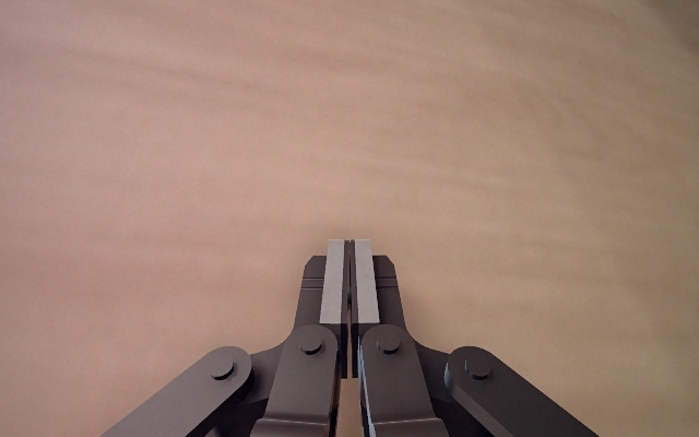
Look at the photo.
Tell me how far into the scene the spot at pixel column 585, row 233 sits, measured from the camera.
~17.7 centimetres
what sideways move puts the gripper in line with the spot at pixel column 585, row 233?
11.6 centimetres right
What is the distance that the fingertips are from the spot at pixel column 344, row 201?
~3.8 centimetres
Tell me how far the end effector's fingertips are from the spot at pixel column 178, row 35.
~12.1 centimetres
